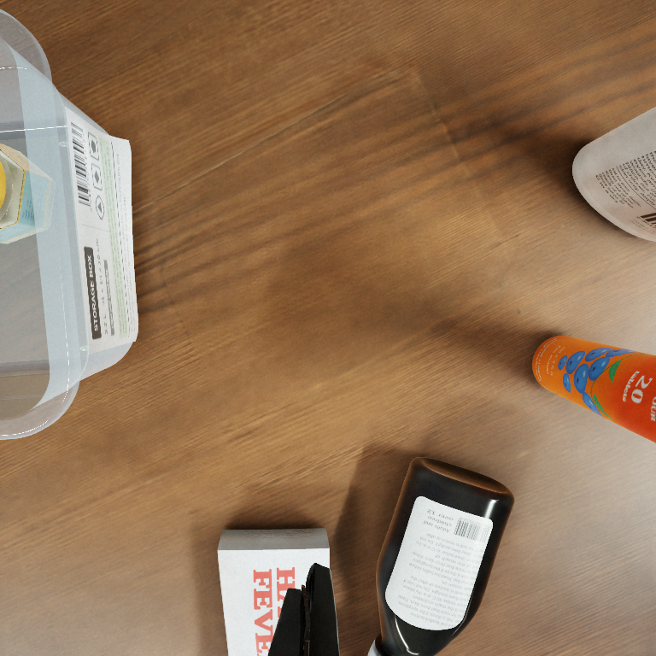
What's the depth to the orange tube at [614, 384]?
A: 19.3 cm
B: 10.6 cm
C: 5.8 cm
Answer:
A
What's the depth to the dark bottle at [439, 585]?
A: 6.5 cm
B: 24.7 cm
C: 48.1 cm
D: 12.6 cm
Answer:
B
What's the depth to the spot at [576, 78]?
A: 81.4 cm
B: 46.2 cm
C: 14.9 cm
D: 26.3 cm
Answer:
D
